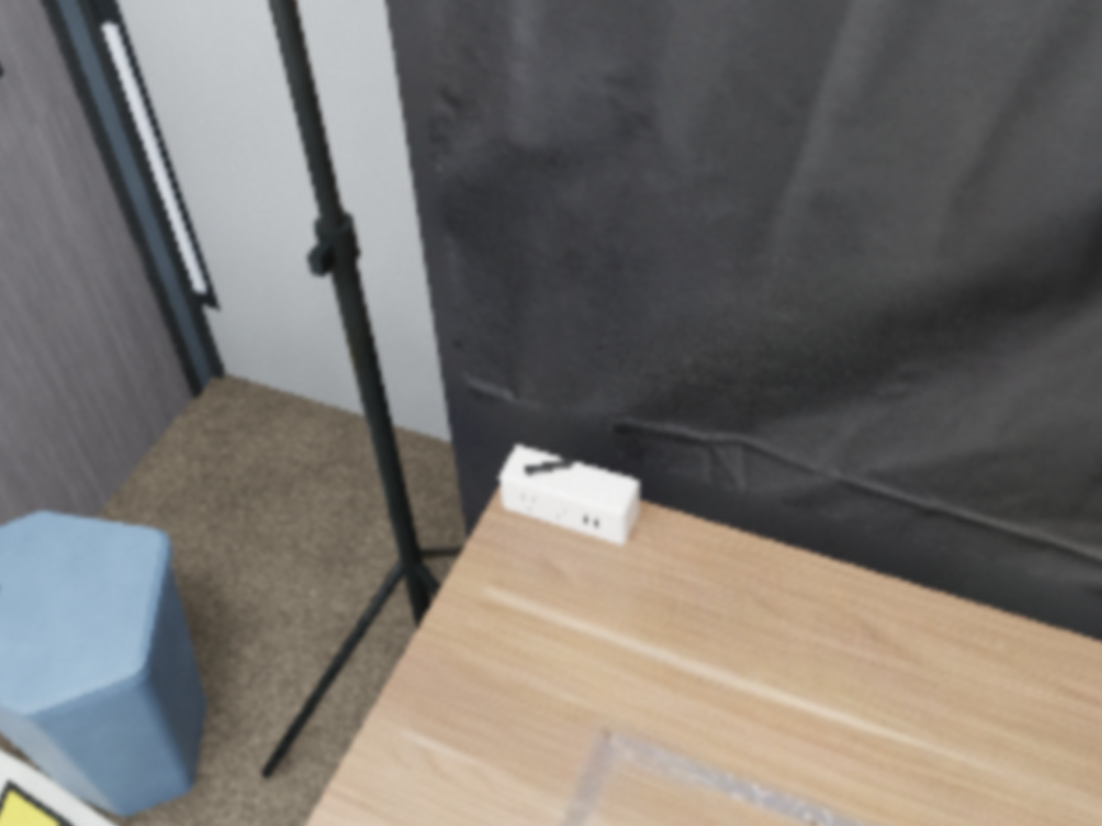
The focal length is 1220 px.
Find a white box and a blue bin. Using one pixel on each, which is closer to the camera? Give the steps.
White box: at (564, 491), depth ≈ 120.6 cm
Blue bin: at (117, 733), depth ≈ 170.1 cm
Comparison: 120.6 < 170.1
Closer: white box
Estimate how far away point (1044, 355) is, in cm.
95.7
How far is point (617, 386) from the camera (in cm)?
121.5
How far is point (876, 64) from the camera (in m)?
0.862
